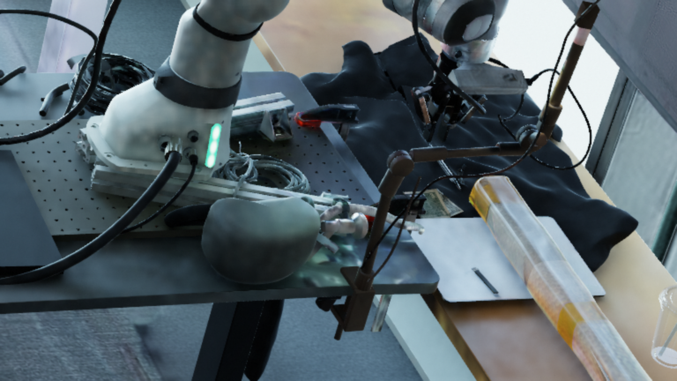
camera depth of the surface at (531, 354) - 397 cm
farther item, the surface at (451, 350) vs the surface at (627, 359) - the surface at (451, 350)
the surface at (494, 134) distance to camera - 447 cm
